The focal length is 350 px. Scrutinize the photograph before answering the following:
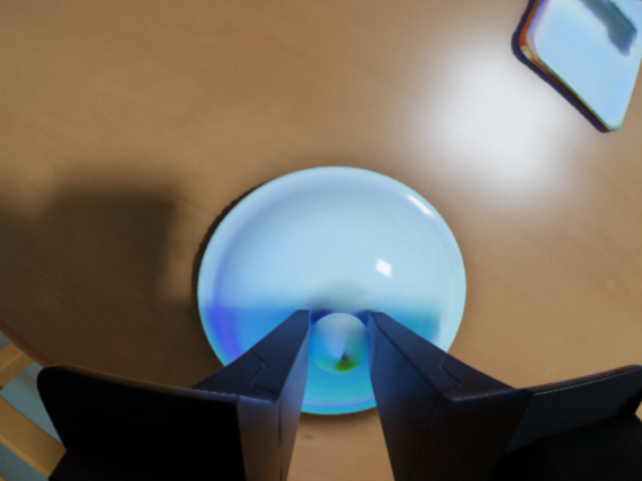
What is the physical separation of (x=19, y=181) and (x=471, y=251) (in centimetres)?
21.0

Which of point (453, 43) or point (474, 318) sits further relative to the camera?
point (474, 318)

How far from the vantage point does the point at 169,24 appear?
0.366 feet

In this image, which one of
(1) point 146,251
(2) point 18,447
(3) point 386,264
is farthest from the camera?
(2) point 18,447

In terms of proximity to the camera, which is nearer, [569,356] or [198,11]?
[198,11]

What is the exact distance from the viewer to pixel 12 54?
10.8 centimetres

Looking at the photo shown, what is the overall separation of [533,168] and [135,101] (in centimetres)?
16.6

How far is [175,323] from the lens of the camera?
13.8cm

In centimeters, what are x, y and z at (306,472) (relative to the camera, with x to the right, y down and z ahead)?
(-0.7, 12.4, 15.7)

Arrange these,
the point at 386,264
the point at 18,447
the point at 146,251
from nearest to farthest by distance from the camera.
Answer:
the point at 386,264, the point at 146,251, the point at 18,447

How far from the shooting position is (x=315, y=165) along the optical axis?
12.5 cm

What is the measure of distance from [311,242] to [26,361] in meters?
0.661

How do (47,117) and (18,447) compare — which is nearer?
(47,117)

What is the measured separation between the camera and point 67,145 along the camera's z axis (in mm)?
120

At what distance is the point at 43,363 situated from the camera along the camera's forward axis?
14.3 cm

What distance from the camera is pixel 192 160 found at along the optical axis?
0.124 m

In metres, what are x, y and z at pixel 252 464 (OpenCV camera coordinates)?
(-0.009, 0.030, 0.039)

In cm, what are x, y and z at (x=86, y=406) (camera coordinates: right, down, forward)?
(-2.9, 2.1, 3.3)

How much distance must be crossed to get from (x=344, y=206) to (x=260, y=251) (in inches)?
1.18

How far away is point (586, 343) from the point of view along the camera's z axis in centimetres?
14.6

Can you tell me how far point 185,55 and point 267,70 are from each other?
0.034m

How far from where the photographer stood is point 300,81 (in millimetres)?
119

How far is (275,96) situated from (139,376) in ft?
0.461
